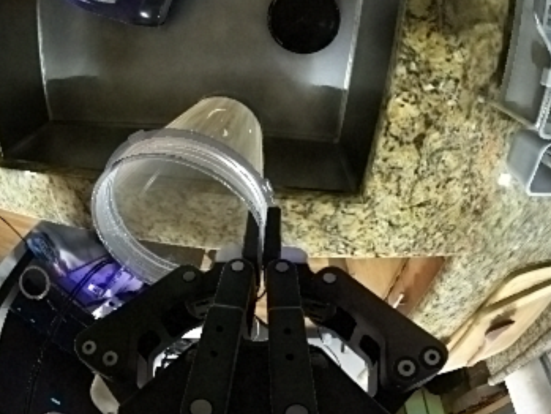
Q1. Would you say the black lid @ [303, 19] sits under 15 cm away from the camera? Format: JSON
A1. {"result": false}

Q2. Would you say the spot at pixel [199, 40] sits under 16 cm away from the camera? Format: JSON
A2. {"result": false}

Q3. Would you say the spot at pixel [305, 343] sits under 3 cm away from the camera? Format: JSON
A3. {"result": false}

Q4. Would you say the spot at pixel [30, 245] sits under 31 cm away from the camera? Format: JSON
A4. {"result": false}

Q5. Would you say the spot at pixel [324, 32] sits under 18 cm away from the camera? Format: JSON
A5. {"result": false}

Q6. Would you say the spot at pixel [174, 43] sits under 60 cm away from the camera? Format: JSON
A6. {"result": true}

